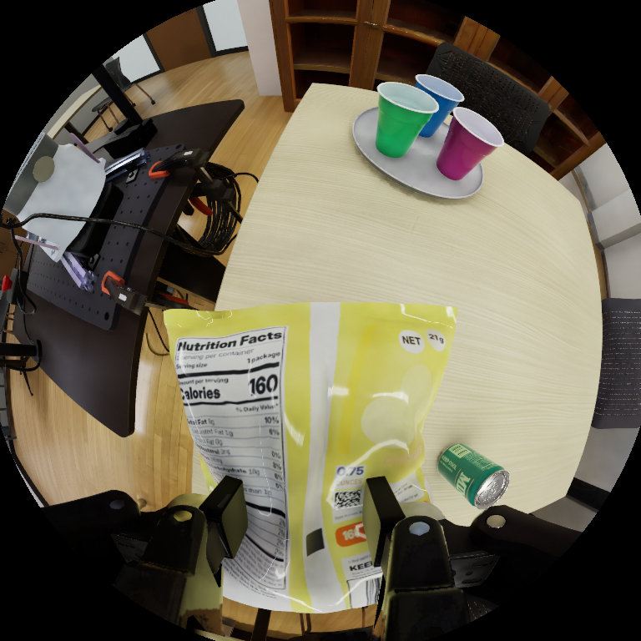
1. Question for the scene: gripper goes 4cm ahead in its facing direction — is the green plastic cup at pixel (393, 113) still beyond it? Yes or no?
yes
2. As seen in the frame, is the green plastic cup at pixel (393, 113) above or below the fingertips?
above
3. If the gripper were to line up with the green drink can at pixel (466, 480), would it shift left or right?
right
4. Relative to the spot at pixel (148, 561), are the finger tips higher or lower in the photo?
higher
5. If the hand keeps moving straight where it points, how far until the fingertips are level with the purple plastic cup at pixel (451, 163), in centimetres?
15.5cm
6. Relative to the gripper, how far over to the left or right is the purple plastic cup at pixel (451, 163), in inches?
8.6in to the right
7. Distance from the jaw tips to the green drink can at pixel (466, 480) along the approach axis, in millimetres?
121mm
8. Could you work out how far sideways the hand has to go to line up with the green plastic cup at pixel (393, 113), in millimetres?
105mm to the right
